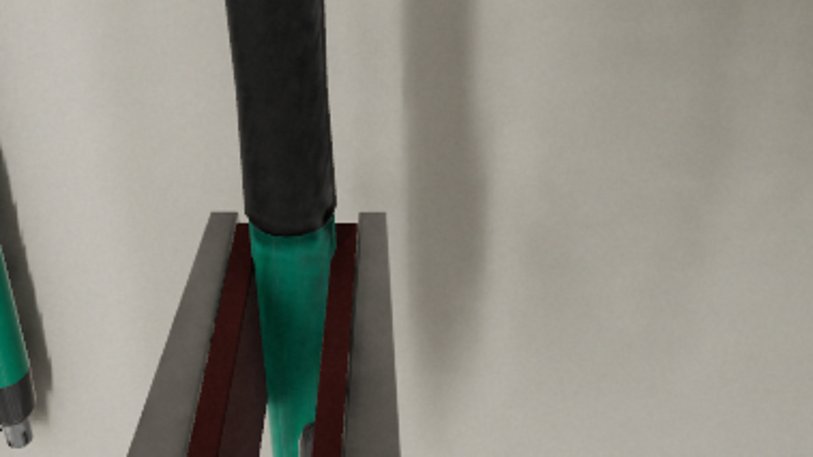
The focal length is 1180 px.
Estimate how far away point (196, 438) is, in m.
0.12
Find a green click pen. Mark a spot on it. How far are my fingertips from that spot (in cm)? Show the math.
Where the fingertips would meet: at (303, 290), depth ≈ 15.4 cm
Green click pen: at (294, 149), depth ≈ 12.9 cm
Ahead = object depth - fingertip depth = 12.9 - 15.4 = -2.5 cm
Right of the fingertips ≈ 0.2 cm
Down from the fingertips ≈ -1.8 cm
Total distance = sqrt(ahead^2 + right^2 + down^2) = sqrt((-2.5)^2 + 0.2^2 + (-1.8)^2) = 3.1 cm
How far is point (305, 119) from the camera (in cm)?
12.7
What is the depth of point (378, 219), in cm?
14.6
